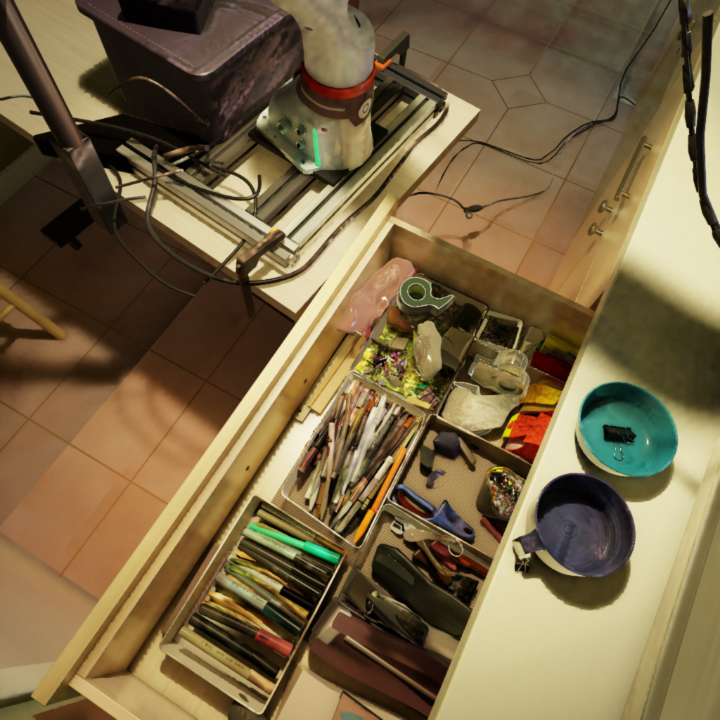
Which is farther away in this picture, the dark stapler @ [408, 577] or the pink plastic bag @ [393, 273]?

The pink plastic bag is further.

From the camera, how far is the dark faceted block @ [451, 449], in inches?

32.9 in.

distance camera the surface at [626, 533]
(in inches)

Estimated at 23.2 in.

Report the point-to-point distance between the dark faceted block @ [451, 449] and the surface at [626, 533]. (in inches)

Roughly 11.5 in.

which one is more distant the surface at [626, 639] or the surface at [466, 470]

I think the surface at [466, 470].

